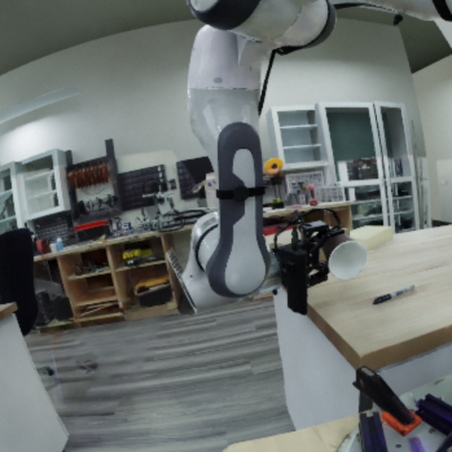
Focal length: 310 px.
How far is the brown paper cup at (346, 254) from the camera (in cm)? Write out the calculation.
Actual size ≈ 9.6 cm
Opposite edges: (339, 234), (354, 276)
Size in the image = √((354 - 339)² + (276 - 234)²) = 45 px
Distance from the camera = focal length · actual size / size in the image = 310 · 9.6 / 45 = 66.1 cm
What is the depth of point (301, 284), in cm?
53.2
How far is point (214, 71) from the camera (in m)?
0.35
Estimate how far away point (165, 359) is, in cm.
226.8
